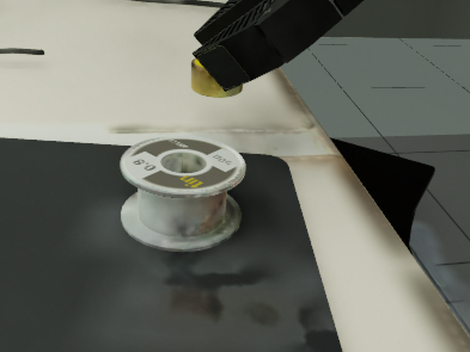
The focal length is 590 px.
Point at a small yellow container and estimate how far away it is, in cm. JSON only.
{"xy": [220, 92], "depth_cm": 32.5}
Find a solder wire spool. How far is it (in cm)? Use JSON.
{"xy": [199, 205], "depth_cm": 26.0}
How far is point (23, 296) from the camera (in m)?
0.228
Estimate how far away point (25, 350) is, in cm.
20.5
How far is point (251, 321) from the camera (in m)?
0.226
